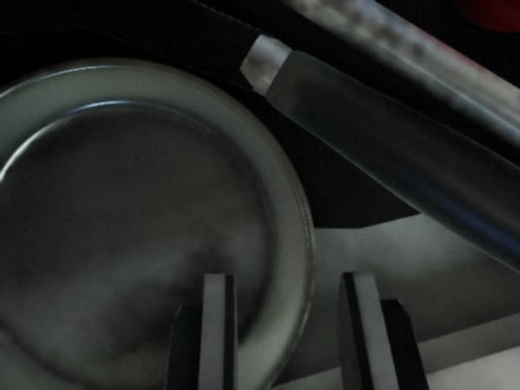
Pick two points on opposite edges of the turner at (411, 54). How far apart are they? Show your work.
Actual size: about 1.0 cm
Opposite edges: (399, 75), (425, 32)
Size in pixels = sqrt((425 - 399)^2 + (75 - 32)^2) = 50 px
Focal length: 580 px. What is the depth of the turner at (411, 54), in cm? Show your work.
Distance = focal length * actual size / size in pixels = 580 * 1.0 / 50 = 11.6 cm
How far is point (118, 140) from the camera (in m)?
0.155
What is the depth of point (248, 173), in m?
0.158
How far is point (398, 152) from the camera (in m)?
0.130
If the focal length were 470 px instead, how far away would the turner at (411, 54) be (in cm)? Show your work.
Distance = focal length * actual size / size in pixels = 470 * 1.0 / 50 = 9.4 cm
